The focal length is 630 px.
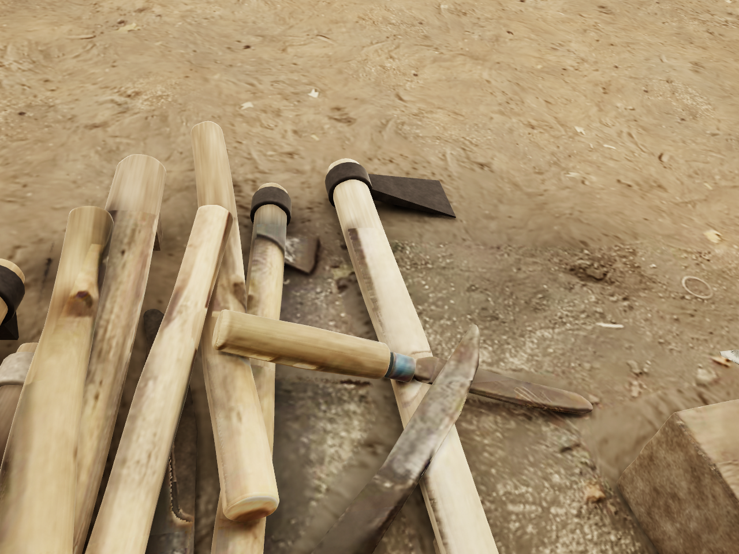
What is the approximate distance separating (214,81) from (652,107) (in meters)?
0.716

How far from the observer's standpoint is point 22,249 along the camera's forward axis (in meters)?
0.676

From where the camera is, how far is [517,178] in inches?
34.08

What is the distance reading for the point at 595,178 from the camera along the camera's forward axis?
89.2 cm

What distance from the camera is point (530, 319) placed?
26.75 inches

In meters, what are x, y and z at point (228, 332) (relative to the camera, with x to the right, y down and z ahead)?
(-0.108, 0.042, 0.482)

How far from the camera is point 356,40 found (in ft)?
3.622

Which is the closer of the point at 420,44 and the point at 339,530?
the point at 339,530

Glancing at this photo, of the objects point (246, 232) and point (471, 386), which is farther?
point (246, 232)

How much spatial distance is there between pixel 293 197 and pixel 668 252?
475 millimetres

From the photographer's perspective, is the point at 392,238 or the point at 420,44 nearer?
the point at 392,238

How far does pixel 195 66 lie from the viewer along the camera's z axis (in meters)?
0.979

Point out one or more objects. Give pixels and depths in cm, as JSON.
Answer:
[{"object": "knife", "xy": [364, 359], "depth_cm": 52.0}, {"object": "wooden stick", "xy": [157, 399], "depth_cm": 46.1}, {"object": "long blade", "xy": [415, 460], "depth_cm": 49.7}]

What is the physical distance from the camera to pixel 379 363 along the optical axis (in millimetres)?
525

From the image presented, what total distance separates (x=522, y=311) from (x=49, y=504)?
0.481 meters

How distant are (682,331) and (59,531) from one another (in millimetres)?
623

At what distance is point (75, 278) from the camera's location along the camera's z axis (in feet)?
1.634

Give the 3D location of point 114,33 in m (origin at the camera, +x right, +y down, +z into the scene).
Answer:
(-0.413, -0.395, 1.024)
